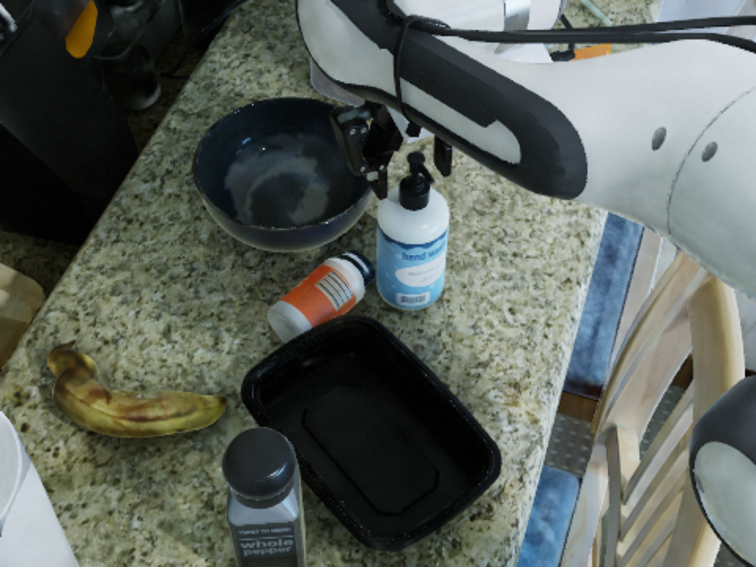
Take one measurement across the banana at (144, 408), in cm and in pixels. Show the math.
Physical size ≈ 13.4 cm
Edge pixels: (56, 378), (202, 428)
Size in the image = √((202 - 56)² + (428 - 378)²) = 154 px
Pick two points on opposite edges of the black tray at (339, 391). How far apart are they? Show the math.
Physical size ≈ 15.3 cm
Edge pixels: (306, 484), (433, 373)
Size in the image = √((433 - 306)² + (484 - 373)²) = 169 px
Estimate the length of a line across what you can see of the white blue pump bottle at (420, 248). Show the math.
Physical size ≈ 6.6 cm
Edge pixels: (376, 246), (447, 250)
Size in the image = √((447 - 376)² + (250 - 246)²) = 71 px
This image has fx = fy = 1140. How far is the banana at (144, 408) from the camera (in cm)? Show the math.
Distance = focal length · physical size / size in the image = 1140 · 13.4 / 154 = 99.2 cm
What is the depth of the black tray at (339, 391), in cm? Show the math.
Distance = focal length · physical size / size in the image = 1140 · 15.3 / 169 = 103.2 cm
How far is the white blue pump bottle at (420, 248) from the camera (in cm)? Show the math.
Distance = focal length · physical size / size in the image = 1140 · 6.6 / 71 = 106.0 cm
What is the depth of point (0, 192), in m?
1.225
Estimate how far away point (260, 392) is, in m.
1.016
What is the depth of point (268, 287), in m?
1.123
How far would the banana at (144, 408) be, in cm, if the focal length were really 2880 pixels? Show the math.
Distance = focal length · physical size / size in the image = 2880 · 13.4 / 154 = 250.6 cm
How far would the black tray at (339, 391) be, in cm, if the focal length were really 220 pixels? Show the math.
Distance = focal length · physical size / size in the image = 220 · 15.3 / 169 = 19.9 cm
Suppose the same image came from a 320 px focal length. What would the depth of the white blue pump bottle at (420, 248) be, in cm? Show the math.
Distance = focal length · physical size / size in the image = 320 · 6.6 / 71 = 29.7 cm
